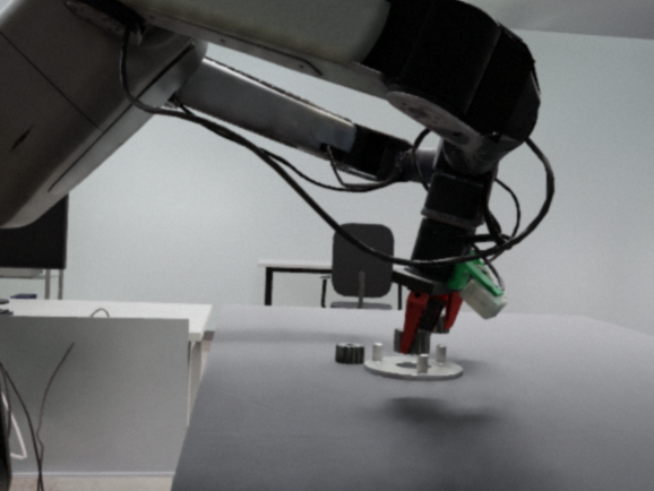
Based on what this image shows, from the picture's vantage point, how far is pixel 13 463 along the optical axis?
1999 millimetres

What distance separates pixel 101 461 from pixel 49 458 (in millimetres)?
133

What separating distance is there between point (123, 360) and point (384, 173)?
1.039 metres

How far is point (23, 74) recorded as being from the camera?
2.736 ft

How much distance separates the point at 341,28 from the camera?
58.1cm

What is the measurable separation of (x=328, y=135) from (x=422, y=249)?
501 millimetres

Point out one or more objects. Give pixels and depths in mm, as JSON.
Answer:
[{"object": "silver carrier plate", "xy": [433, 370], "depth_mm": 1035}, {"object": "metal planetary gear", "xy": [422, 344], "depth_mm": 877}]

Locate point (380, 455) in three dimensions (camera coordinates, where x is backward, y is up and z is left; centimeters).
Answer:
(-67.0, -18.4, -4.7)

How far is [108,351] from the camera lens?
201.2 centimetres

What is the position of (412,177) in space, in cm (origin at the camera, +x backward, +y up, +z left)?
(-126.9, 11.4, -14.3)

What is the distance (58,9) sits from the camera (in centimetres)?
81.9

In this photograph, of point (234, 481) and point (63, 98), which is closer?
point (234, 481)

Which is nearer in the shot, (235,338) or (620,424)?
(620,424)

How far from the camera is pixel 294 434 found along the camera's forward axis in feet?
2.371

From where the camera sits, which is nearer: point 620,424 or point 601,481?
point 601,481

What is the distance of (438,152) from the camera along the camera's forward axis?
0.847 metres

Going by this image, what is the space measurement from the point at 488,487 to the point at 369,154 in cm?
80.5

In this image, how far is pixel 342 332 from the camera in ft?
4.681
